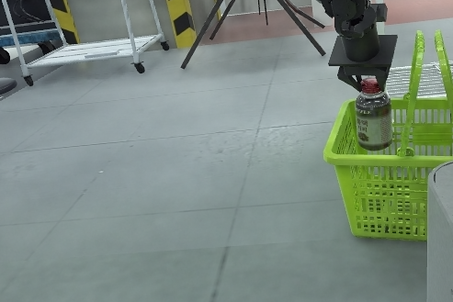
(1) What's the real length of the red capped bottle seen at (379, 112), longest dimension?
Solution: 0.11 meters
(2) Farther one, the rolling rack seen at (67, 55) or the red capped bottle seen at (379, 112)?
Solution: the rolling rack
(3) open gripper how much for the red capped bottle seen at (379, 112)?
Solution: 0.06 meters
